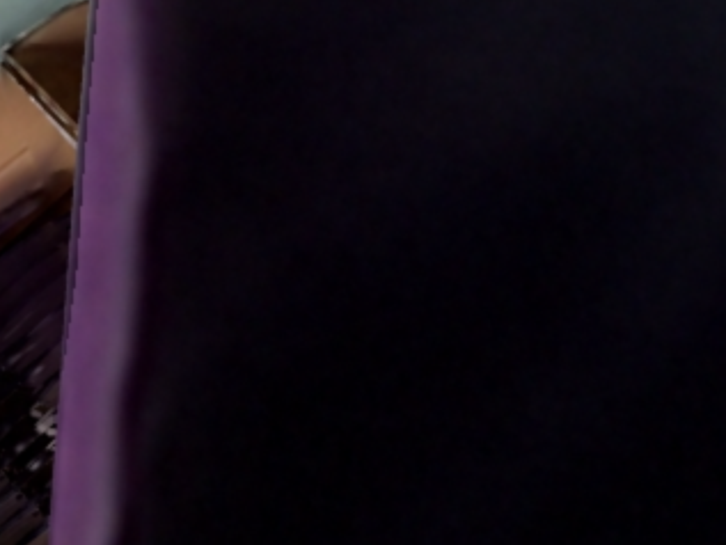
Prompt: How far does the spot at pixel (x=150, y=255) lie from the point of view of this shot (centimeters)? A rough figure will do. Tell me briefly.
Response: It's about 9 centimeters away.

Prompt: How far does the spot at pixel (x=264, y=30) lie from the point of view of this shot (centimeters)? A rough figure will do. Tell me briefly.
Response: It's about 9 centimeters away.

Prompt: How far does the spot at pixel (x=397, y=220) lie from the point of view of this shot (centimeters)? A rough figure will do. Tell me briefly.
Response: It's about 9 centimeters away.

Prompt: How far does the spot at pixel (x=715, y=152) lie from the point of view of this shot (centimeters)? A rough figure will do. Tell me briefly.
Response: It's about 9 centimeters away.

Prompt: How far does the spot at pixel (x=104, y=449) lie from the point of view of this shot (centimeters)? A rough figure will do. Tell me briefly.
Response: It's about 9 centimeters away.

